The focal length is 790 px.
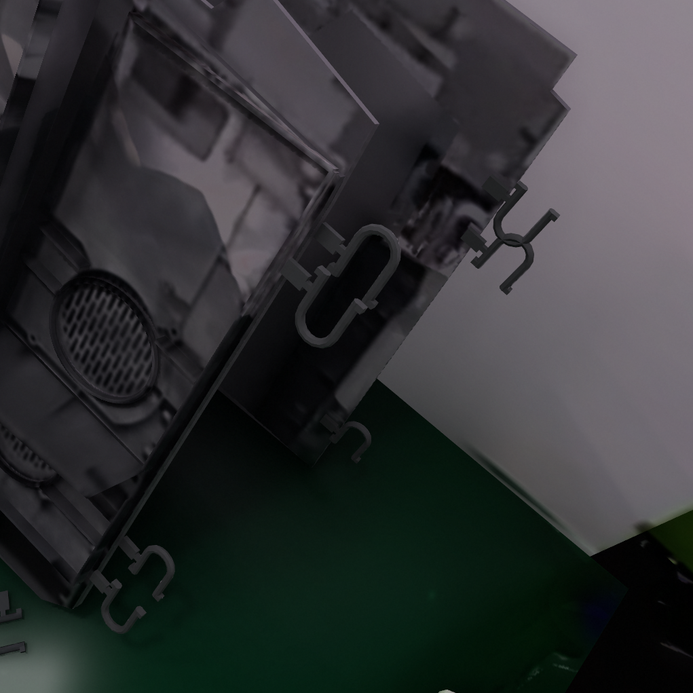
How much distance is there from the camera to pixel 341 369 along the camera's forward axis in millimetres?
538

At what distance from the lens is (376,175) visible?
0.44 m

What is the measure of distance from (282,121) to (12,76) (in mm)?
115

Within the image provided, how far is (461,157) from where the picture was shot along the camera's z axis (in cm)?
41.2

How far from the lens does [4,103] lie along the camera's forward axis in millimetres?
334

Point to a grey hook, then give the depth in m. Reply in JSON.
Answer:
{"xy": [0, 602], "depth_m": 0.513}

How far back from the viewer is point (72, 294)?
41.3 centimetres

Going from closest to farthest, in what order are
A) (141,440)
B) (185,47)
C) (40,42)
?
1. (40,42)
2. (185,47)
3. (141,440)

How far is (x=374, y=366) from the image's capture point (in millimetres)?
520

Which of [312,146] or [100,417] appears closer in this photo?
[312,146]

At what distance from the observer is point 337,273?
34.2cm

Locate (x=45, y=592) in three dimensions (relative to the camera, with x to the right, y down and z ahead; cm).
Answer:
(-19.3, 15.7, 50.6)

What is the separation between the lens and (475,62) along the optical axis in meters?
0.38

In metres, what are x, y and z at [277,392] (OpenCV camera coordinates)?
(-0.051, 0.034, 0.584)

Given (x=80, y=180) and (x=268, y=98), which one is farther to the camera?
(x=80, y=180)

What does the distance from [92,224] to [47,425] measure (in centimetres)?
10.8

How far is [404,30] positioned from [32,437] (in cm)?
27.9

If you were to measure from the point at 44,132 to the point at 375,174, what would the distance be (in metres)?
0.18
